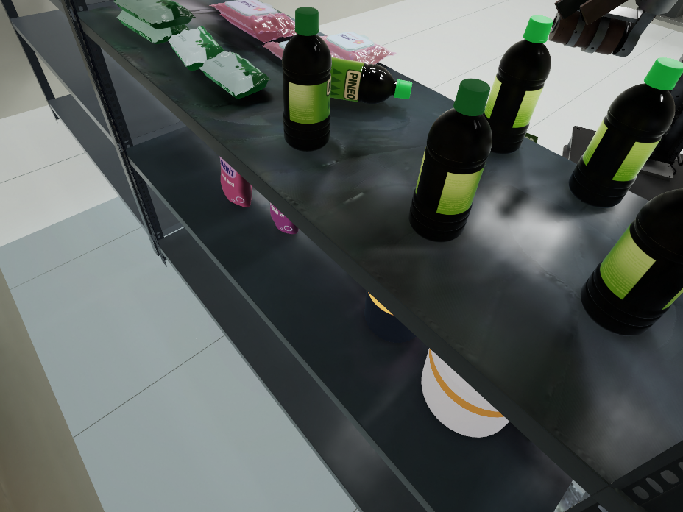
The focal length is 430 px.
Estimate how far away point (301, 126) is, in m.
0.601
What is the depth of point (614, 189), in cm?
55.0
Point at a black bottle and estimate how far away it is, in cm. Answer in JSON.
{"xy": [513, 123], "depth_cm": 61.3}
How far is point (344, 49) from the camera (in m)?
0.844
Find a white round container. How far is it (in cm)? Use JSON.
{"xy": [444, 401], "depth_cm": 68.0}
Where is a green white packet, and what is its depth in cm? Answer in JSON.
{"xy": [254, 81], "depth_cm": 73.0}
